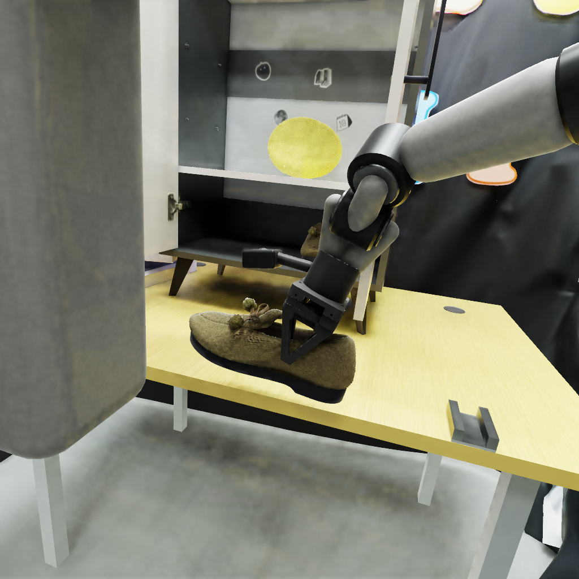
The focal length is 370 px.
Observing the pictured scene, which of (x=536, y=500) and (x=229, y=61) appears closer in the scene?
(x=229, y=61)

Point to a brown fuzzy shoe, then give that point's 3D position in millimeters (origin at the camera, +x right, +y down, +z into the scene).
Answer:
[335, 367], at (57, 97, 460)

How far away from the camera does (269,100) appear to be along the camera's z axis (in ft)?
3.467

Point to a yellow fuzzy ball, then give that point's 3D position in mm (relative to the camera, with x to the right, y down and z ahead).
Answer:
(310, 156), at (50, -314, 878)

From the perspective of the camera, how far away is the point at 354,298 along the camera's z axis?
0.849m

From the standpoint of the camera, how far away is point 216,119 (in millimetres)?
1055

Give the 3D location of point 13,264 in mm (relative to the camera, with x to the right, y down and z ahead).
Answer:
(-119, -11, 160)

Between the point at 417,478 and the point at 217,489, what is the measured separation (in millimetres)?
759

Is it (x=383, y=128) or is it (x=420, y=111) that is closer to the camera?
(x=383, y=128)

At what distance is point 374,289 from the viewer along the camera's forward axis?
0.795 meters

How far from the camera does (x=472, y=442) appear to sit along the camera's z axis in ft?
1.660

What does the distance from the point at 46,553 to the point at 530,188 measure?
1.835m

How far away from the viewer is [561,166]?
1203 mm

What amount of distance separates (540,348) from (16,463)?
6.154ft

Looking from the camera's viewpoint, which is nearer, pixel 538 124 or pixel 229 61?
pixel 538 124

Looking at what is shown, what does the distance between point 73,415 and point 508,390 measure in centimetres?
69.4

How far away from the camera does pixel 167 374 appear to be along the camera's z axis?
618 millimetres

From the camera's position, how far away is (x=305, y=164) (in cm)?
89.1

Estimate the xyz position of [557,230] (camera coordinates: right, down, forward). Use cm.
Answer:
(87.0, -19.0, 120.4)
